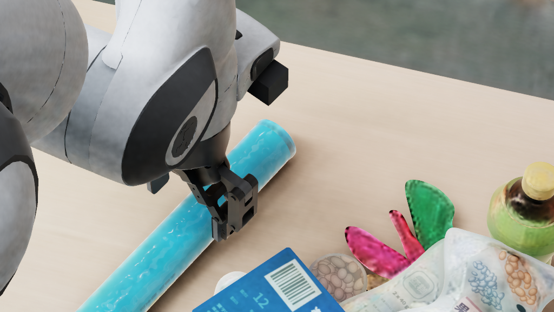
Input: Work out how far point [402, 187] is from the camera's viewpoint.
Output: 1.41 meters
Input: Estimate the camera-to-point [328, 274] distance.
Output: 1.33 meters
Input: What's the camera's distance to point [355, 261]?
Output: 1.34 meters
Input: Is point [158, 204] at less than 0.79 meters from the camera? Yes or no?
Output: no
